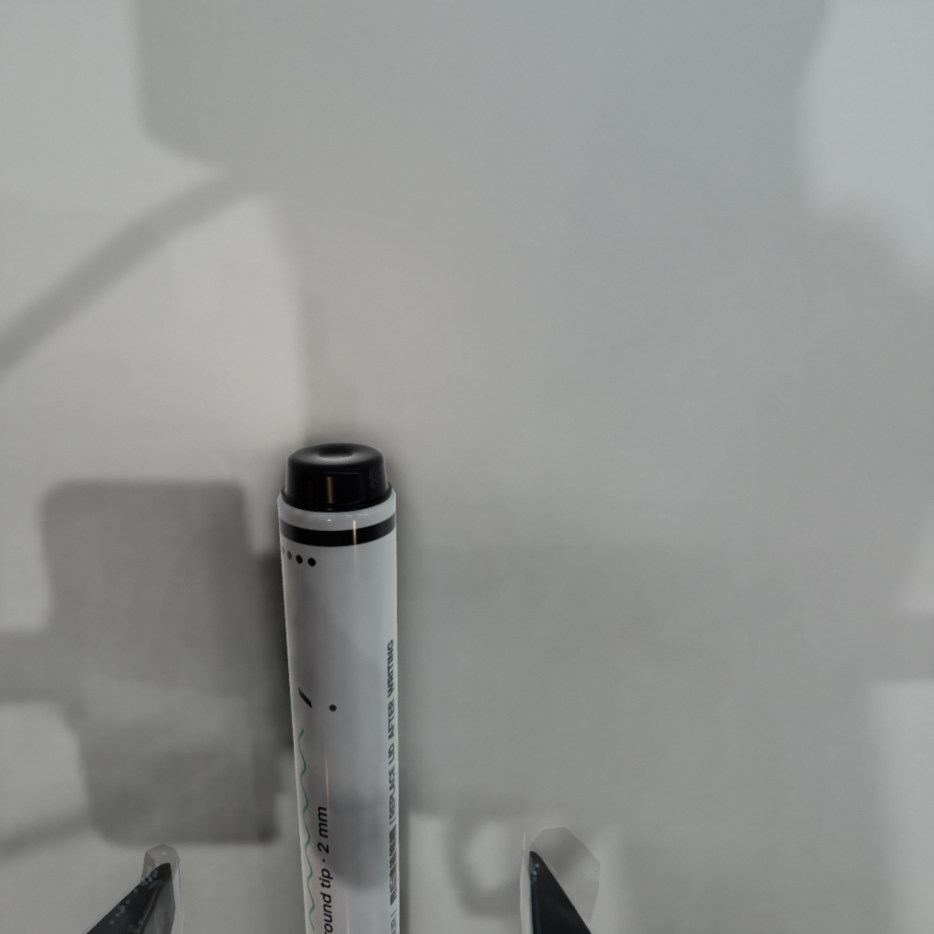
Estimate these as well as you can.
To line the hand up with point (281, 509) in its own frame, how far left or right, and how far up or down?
0.8cm to the left, then 5.0cm up.

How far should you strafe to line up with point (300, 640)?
0.6cm to the left.

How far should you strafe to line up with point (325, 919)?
0.5cm to the left.

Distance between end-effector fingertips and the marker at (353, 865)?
~1.1cm.

